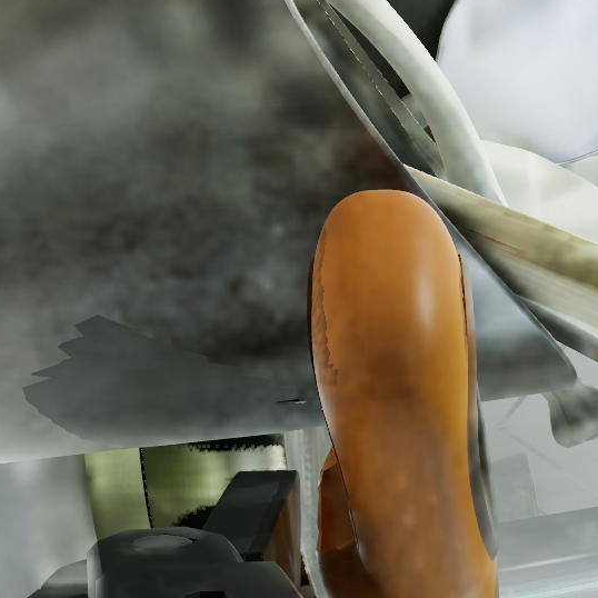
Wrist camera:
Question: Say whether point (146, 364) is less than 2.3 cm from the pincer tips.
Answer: no

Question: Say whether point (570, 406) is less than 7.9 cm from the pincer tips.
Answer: no

